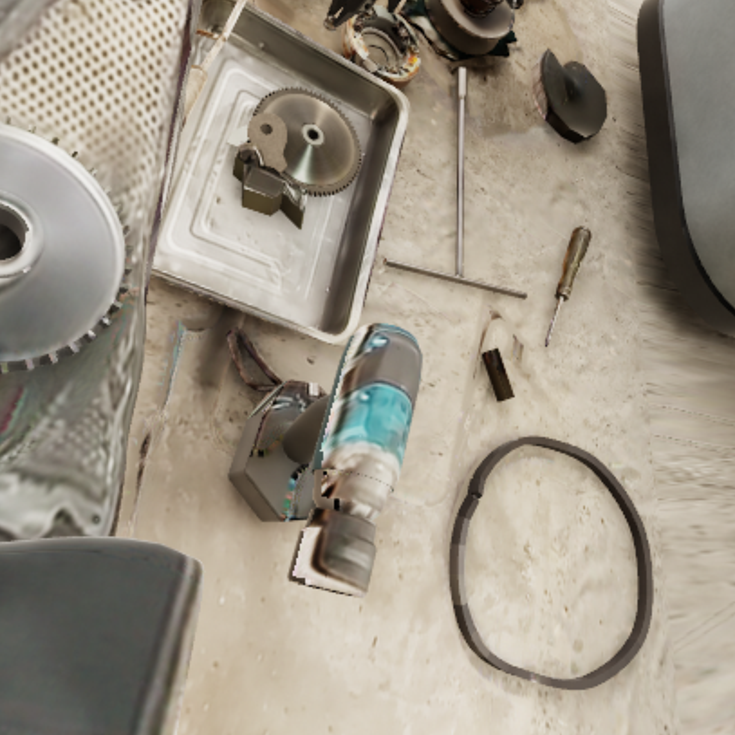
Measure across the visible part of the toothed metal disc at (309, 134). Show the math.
Actual size: about 12.5 cm
Endpoints: (284, 88), (340, 191)
Size in the image = sqrt((340 - 284)^2 + (191 - 88)^2) = 117 px
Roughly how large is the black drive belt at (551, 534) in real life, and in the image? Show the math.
Actual size: about 27.5 cm
Endpoints: (551, 438), (551, 686)
Size in the image = 686 - 438 = 248 px
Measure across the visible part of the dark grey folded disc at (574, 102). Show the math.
Actual size: about 13.5 cm
Endpoints: (536, 59), (599, 131)
Size in the image = sqrt((599 - 536)^2 + (131 - 59)^2) = 96 px
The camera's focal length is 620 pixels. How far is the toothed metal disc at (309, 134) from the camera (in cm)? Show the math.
Depth = focal length * actual size / size in the image = 620 * 12.5 / 117 = 66.2 cm
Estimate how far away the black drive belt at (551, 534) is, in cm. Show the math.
Depth = focal length * actual size / size in the image = 620 * 27.5 / 248 = 68.8 cm
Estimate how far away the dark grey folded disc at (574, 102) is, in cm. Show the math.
Depth = focal length * actual size / size in the image = 620 * 13.5 / 96 = 87.2 cm
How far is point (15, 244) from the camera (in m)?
0.269
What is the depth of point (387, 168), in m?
0.688
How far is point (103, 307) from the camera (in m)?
0.268
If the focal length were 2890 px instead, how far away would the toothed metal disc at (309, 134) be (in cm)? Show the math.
Depth = focal length * actual size / size in the image = 2890 * 12.5 / 117 = 308.8 cm
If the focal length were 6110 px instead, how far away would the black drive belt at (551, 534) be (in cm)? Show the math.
Depth = focal length * actual size / size in the image = 6110 * 27.5 / 248 = 677.5 cm
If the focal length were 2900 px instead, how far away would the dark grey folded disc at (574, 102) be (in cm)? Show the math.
Depth = focal length * actual size / size in the image = 2900 * 13.5 / 96 = 407.8 cm
